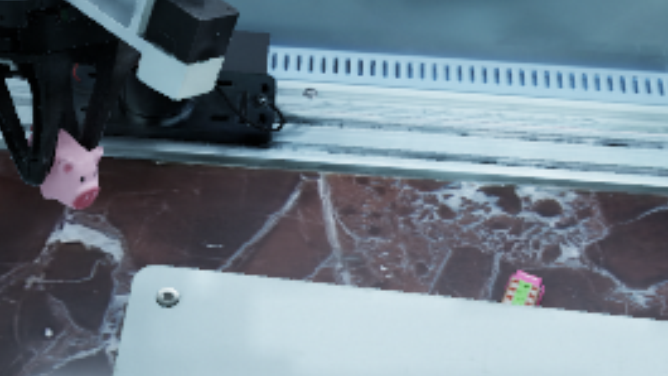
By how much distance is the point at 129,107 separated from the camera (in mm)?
1211

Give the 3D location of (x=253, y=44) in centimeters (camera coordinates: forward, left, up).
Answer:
(129.8, 7.3, 12.9)

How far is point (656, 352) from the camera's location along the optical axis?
71.0cm

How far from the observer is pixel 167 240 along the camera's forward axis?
116.3cm

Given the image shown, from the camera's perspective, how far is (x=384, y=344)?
0.702 meters

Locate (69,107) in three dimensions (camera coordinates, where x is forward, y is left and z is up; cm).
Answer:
(77.5, 14.3, 4.4)

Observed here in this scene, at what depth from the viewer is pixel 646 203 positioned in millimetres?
1222

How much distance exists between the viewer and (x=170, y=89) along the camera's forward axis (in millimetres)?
682

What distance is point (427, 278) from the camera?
1.157 metres

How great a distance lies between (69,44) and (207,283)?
0.451ft

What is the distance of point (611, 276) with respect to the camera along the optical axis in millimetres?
1172

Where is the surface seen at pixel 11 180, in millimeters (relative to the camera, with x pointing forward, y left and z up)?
(1192, 269, 6)

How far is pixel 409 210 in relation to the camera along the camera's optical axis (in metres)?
1.199
